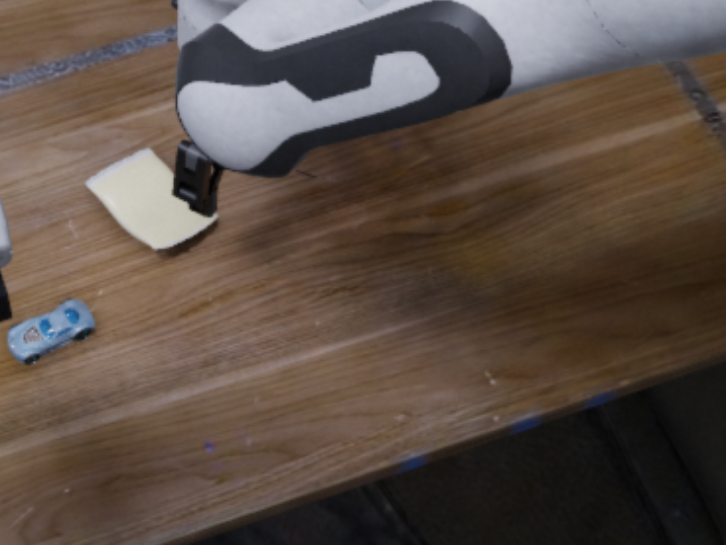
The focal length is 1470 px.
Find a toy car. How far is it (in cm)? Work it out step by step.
Location: (50, 326)
Edge pixels: (10, 350), (90, 311)
Apparent size = sqrt((90 - 10)^2 + (350 - 311)^2) = 89 px
Actual size ≈ 7.5 cm
Distance = focal length * actual size / apparent size = 1470 * 7.5 / 89 = 123.9 cm
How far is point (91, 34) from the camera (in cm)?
142.8
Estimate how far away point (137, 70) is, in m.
1.403
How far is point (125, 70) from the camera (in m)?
1.403
